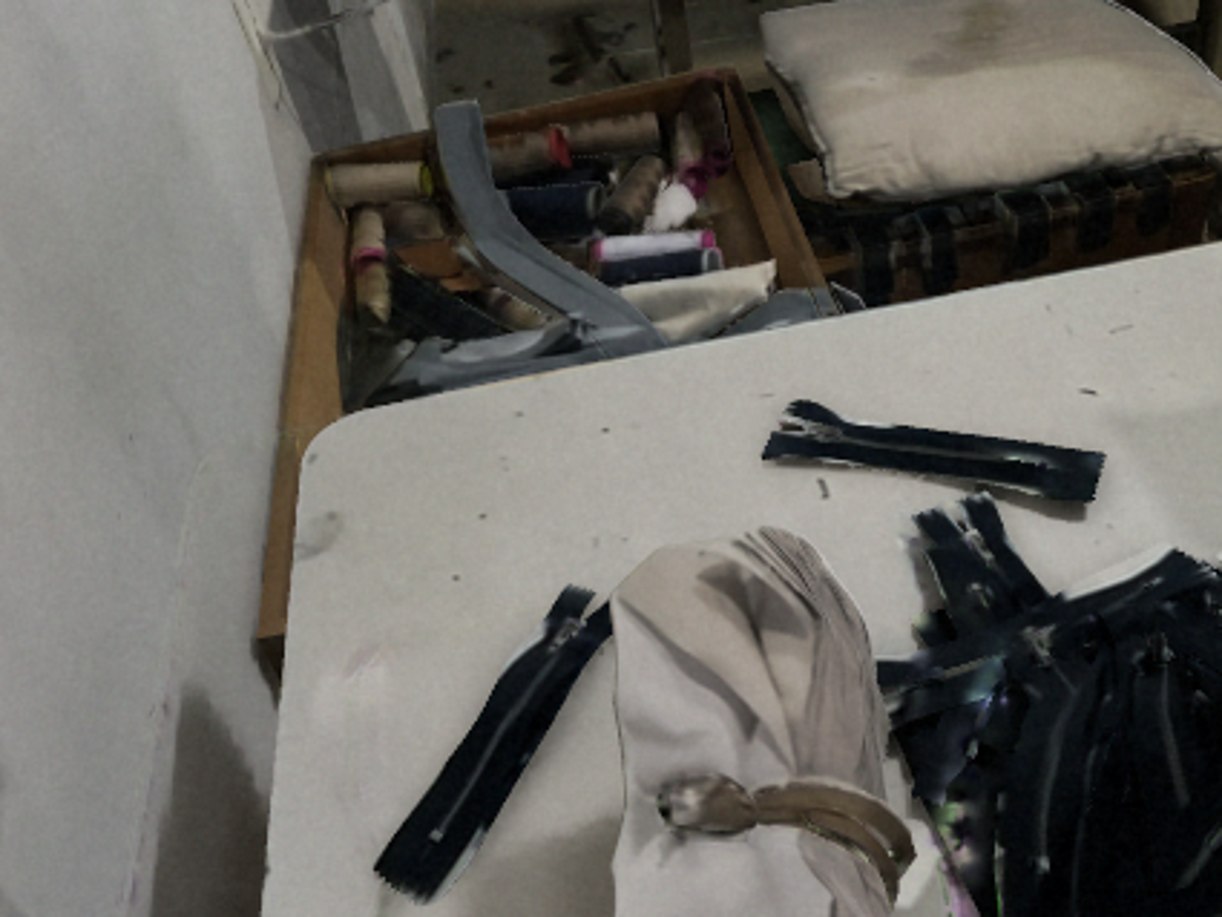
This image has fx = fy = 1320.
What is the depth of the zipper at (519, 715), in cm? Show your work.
Physical size ~ 13.8 cm
Edges: (402, 893), (584, 618)
Size in pixels = sqrt((584 - 402)**2 + (893 - 618)**2) = 330 px
Depth = focal length * physical size / size in pixels = 1320 * 13.8 / 330 = 55.2 cm
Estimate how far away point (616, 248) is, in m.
1.258
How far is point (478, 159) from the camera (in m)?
1.316
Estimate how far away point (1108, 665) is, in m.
0.509
